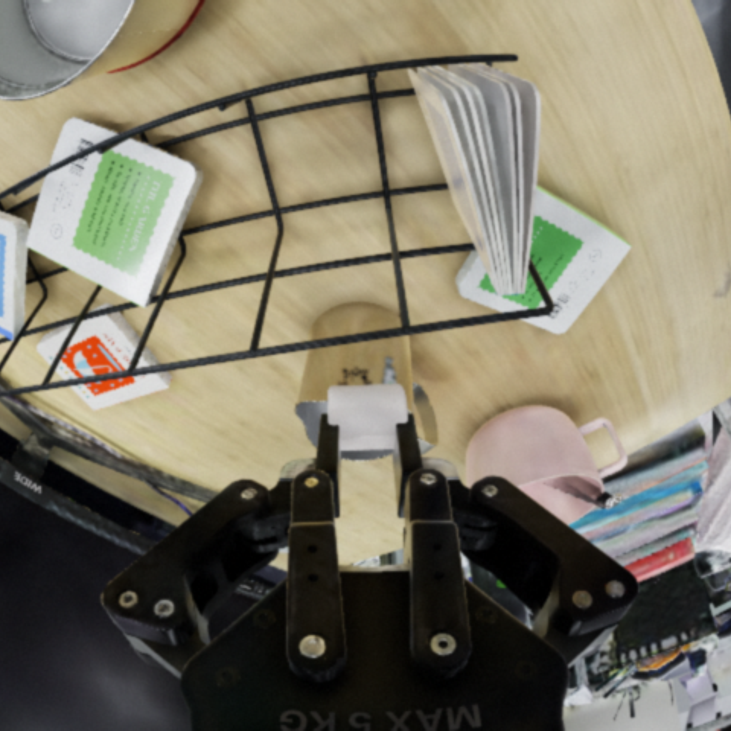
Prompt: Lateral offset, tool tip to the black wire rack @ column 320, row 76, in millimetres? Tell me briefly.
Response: 19 mm left or so.

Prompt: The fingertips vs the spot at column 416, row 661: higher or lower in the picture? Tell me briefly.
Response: In the picture, the fingertips appear higher than the spot at column 416, row 661.

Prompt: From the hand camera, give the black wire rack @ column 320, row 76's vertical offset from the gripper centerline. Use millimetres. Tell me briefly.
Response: Move 141 mm up.

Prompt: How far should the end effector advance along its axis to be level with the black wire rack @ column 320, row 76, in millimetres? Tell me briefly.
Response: 49 mm.

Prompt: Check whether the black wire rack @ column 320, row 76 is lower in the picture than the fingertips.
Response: No.

